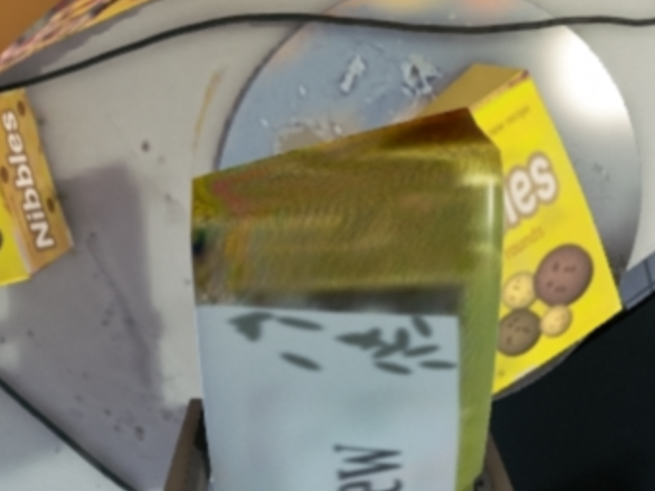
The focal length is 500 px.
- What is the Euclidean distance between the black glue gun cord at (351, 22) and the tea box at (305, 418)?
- Around 193 mm.
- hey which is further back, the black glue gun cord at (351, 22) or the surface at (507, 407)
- The surface at (507, 407) is the more distant one.
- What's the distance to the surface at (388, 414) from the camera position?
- About 104 mm from the camera.
